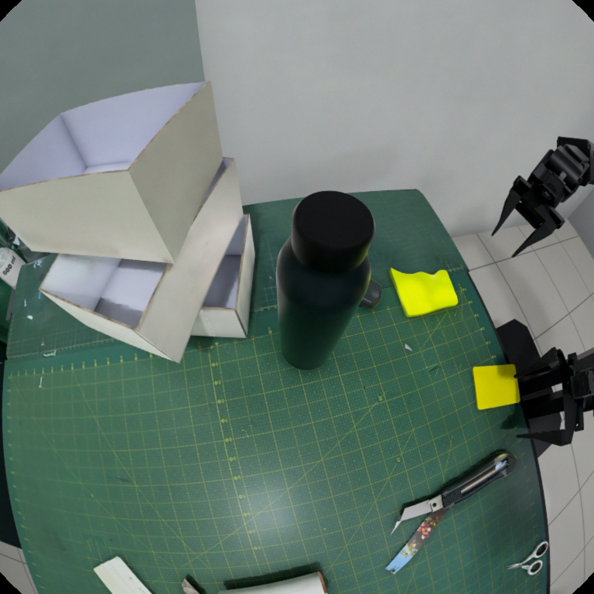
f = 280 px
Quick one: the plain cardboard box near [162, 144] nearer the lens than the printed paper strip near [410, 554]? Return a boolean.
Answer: true
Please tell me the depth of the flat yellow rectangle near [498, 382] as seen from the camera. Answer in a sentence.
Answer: The camera is 13.6 inches from the flat yellow rectangle near [498, 382].
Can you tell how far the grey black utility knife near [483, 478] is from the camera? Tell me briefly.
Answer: 10.6 inches from the camera.
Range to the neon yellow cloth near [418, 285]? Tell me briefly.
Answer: Depth: 16.4 inches.
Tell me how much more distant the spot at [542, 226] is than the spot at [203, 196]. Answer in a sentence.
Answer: It's 2.0 inches deeper.
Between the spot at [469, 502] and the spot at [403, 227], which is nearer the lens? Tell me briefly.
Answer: The spot at [469, 502].
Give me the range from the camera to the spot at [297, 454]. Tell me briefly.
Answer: About 12.1 inches.
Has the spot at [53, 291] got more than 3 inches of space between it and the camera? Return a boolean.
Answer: true
